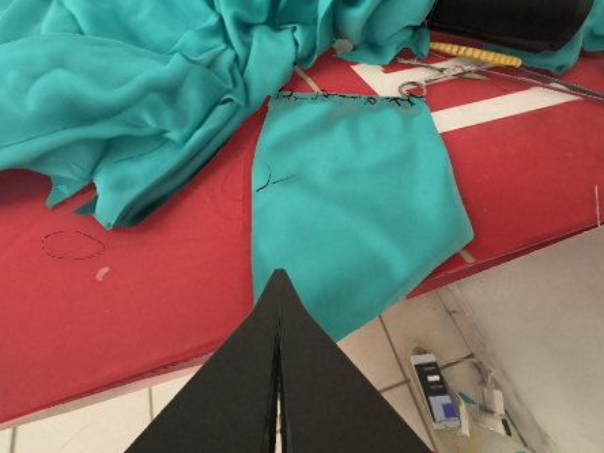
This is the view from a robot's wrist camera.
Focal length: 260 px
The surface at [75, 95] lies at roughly fifteen centimetres from the camera.
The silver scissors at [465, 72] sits twenty-three centimetres from the camera.
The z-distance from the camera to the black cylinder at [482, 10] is twenty-one centimetres.
